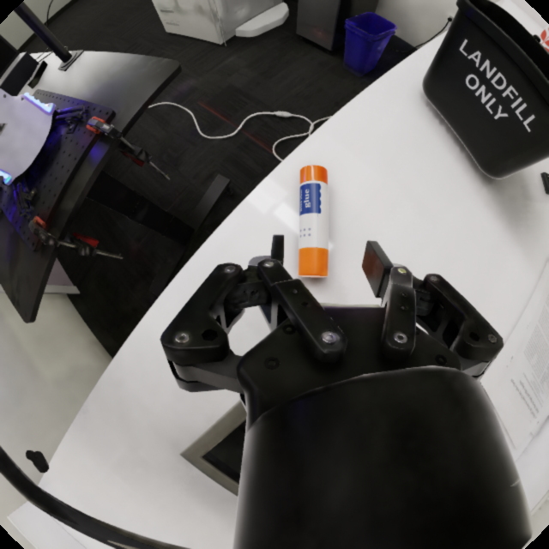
What side-to-side motion aligns the claw with pixel (422, 112)? Round it.
Answer:
Right: 15 centimeters
What side-to-side motion aligns the claw with pixel (502, 318)? Round it.
Answer:
Right: 25 centimeters
how far is the hand from the glue stick at (313, 231) at the finger tips
Round it.
Answer:
Approx. 5 centimeters
is it lined up with pixel (315, 141) within 4 centimeters or not
Reply YES or NO.
Answer:
NO
gripper pushed 29 centimeters where it points... still short of pixel (315, 141)? Reply YES or NO.
Answer:
NO
tcp to pixel (502, 318) along the approach axis, how far
Round it.
Answer:
Approx. 2 centimeters
